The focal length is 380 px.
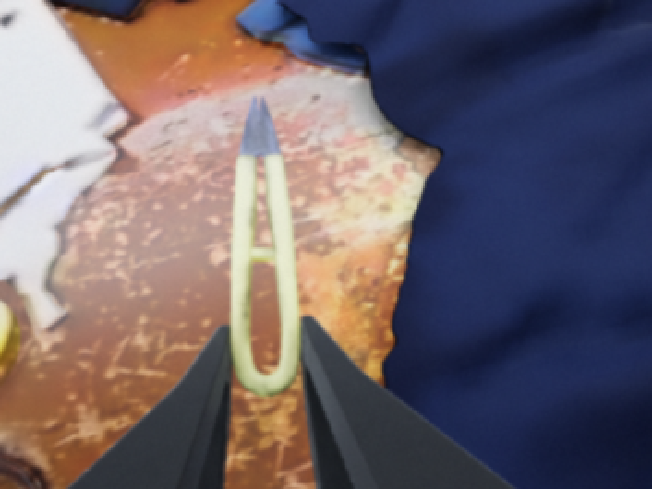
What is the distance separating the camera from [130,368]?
228 millimetres

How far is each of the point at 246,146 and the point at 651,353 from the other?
0.680ft

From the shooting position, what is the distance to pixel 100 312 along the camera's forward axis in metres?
0.24

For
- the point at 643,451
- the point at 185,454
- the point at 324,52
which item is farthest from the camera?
the point at 324,52

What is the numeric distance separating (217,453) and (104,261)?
0.22 m

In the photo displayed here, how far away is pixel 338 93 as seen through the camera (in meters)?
0.32

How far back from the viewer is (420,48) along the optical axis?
0.29 metres

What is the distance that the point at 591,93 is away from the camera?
0.833 ft

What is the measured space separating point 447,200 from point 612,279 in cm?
9.2

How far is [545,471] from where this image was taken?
0.19 m

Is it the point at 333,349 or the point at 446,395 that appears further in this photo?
the point at 446,395

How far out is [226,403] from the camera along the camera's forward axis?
96 mm

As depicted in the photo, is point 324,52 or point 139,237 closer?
point 139,237

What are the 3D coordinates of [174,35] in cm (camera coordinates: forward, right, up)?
(33.7, -14.8, 19.8)

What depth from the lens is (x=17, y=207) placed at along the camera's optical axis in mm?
261

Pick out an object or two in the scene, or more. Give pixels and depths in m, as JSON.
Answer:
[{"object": "yellow handled thread snips", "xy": [259, 384], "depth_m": 0.098}]

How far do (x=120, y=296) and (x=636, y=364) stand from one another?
0.29 metres

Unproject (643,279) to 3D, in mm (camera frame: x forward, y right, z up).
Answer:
(214, 151, -17)
